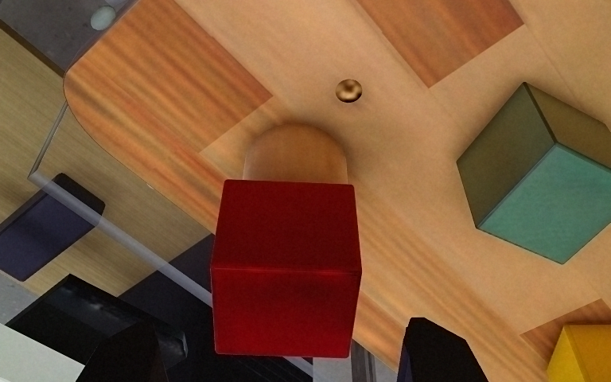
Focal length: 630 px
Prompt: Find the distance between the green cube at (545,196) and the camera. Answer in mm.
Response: about 150 millimetres

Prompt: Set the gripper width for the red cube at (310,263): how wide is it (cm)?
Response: about 3.0 centimetres

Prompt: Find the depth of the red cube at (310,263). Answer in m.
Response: about 0.125 metres

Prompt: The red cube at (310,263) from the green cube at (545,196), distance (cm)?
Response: about 6.3 centimetres

